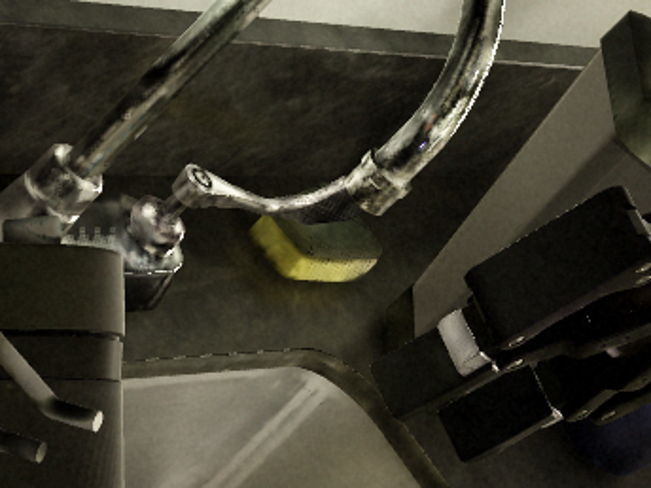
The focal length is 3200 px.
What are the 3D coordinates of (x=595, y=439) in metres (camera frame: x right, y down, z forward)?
(0.147, 0.107, 1.746)

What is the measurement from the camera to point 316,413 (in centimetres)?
164.8

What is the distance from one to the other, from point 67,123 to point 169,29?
0.217 feet

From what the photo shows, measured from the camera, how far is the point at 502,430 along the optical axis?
1107 millimetres

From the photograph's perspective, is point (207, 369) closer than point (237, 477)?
Yes

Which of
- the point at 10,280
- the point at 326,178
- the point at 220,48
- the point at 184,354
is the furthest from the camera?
the point at 326,178

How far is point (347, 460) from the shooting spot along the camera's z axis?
1.652m

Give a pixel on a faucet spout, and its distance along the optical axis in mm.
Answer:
[468, 63], 1254 mm

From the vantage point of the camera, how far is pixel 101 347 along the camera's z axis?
0.912m

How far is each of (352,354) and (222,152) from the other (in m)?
0.125

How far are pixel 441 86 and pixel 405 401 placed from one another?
24.2 cm

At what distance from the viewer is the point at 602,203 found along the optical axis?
100.6 centimetres

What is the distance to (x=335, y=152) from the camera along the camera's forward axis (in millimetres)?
1753

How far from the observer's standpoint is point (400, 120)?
1772mm

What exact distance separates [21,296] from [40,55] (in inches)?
21.76

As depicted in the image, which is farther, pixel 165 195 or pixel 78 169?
pixel 165 195

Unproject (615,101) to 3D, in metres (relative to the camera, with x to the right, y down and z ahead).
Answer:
(0.143, -0.071, 1.583)

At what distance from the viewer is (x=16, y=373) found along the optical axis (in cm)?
69.6
